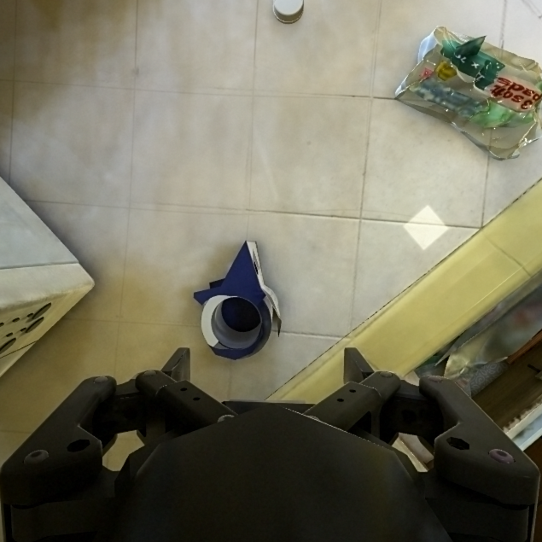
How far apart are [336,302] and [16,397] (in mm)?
316

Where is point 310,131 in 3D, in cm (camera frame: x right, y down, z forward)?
(3.5, -12.7, 29.8)

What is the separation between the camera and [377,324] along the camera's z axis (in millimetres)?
307

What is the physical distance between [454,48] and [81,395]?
35.0 cm

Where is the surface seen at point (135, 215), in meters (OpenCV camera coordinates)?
(-0.126, -0.052, 0.305)

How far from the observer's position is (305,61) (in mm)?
293

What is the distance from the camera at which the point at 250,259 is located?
249 mm

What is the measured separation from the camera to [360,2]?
0.946 ft

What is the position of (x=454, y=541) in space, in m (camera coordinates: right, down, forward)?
(0.050, 0.074, 0.096)

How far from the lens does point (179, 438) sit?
0.229ft

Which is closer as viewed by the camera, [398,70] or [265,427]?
[265,427]

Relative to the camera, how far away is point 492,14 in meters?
0.288

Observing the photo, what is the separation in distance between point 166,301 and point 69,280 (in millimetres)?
82

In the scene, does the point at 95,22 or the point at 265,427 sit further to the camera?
the point at 95,22

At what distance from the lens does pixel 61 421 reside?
0.108 m

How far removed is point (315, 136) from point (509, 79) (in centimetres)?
16.2

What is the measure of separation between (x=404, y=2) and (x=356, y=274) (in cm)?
24.4

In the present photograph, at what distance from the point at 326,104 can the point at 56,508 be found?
1.030ft

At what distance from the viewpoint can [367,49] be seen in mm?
291

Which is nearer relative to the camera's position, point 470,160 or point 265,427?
point 265,427

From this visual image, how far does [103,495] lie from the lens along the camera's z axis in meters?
0.090
